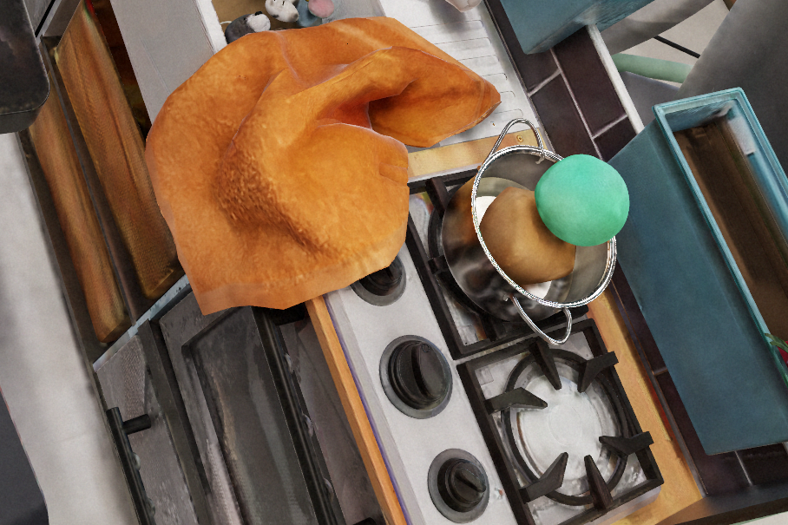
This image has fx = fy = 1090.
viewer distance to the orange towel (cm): 76.5
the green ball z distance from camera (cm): 73.5
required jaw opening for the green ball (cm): 6.5
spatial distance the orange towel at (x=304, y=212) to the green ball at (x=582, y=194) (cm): 19.4
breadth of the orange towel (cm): 29.7
